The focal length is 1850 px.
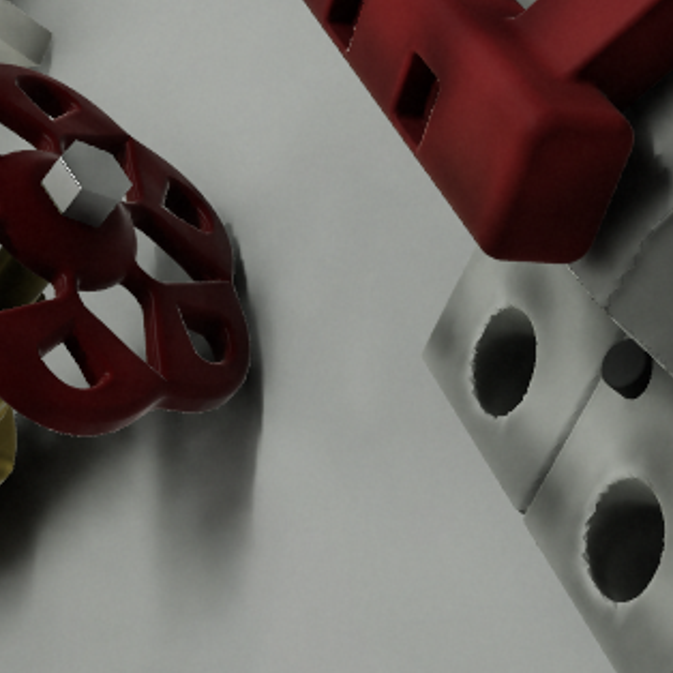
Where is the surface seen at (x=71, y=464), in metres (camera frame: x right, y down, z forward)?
(-0.031, 0.015, 0.217)

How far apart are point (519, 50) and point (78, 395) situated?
4.00 inches

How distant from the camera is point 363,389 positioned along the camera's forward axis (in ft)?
0.623

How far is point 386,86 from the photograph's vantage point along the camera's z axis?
0.092m

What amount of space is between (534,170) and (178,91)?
16.1cm

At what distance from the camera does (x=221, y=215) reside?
0.220 meters

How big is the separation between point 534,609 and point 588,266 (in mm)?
81

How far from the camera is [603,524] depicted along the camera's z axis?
0.370ft

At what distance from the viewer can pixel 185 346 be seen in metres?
0.194

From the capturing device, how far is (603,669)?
0.156 meters

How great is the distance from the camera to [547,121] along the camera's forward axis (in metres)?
0.081

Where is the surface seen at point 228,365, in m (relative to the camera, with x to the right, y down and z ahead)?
(-0.011, 0.003, 0.197)

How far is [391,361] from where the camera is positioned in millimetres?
189

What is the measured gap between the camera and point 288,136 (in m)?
0.218

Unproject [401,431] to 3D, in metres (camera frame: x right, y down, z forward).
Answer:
(0.006, 0.009, 0.183)
